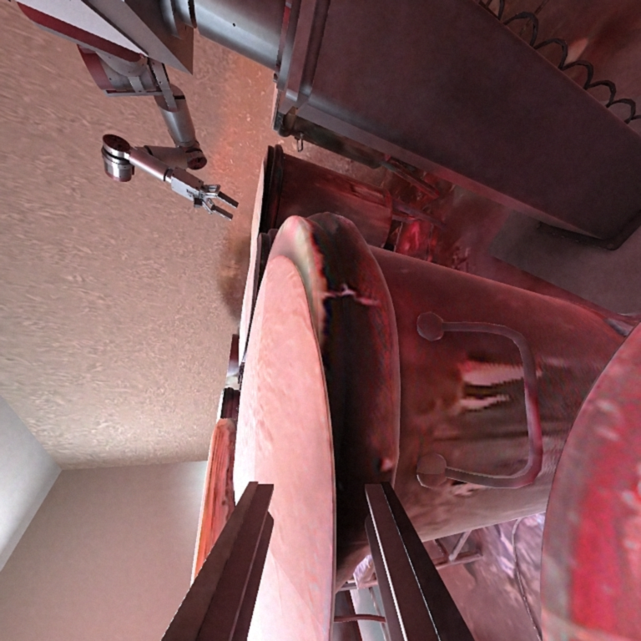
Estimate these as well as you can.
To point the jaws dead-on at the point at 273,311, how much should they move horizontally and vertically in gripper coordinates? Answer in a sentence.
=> Shift 42 millimetres left and 95 millimetres up.
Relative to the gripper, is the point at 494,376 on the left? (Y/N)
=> N
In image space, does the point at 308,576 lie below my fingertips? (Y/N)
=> Y.
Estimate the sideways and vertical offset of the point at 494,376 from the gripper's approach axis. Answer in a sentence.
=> You'd move 147 millimetres right and 41 millimetres up.
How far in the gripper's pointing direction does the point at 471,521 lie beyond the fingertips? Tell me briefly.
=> 105 millimetres or so.
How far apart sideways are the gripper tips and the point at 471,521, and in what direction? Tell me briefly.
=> 138 millimetres right, approximately.
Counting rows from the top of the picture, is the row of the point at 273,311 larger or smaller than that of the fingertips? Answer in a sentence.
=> The row number is smaller for the point at 273,311.
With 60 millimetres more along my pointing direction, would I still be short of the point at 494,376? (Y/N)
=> Y
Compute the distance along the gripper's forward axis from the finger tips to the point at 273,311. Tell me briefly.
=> 99 millimetres ahead.
